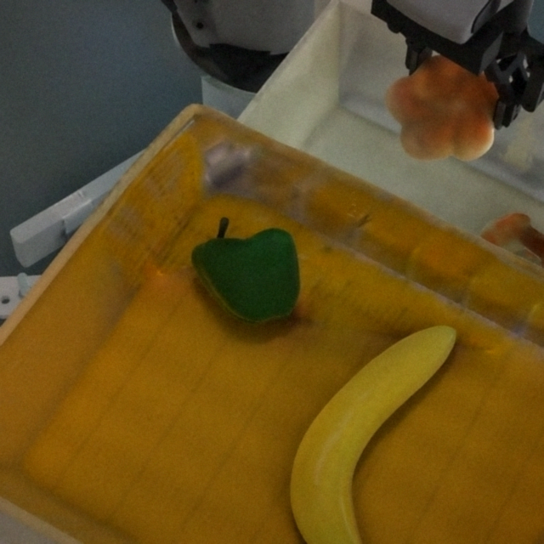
> Going by depth from the camera, is point (172, 101) the nearer one relative to the yellow banana at pixel (329, 523)? (Y/N)
N
> please estimate depth for the green bell pepper at pixel (269, 286)
(in inches)
40.7 in
> Determine whether point (152, 62) is positioned at a distance of less than 150 in from the camera. (Y/N)
Y
> Estimate the distance from the camera to point (167, 415). (in inches)
40.9 in
> So which is further, point (69, 65) or point (70, 368)?
point (69, 65)
> Is it more than 80 in from the camera to point (254, 304)? (Y/N)
N
> what is distance between point (167, 415) and the yellow banana at pixel (329, 523)
(in inches)
5.7 in
> distance camera point (53, 17)
(in inches)
101.9 in
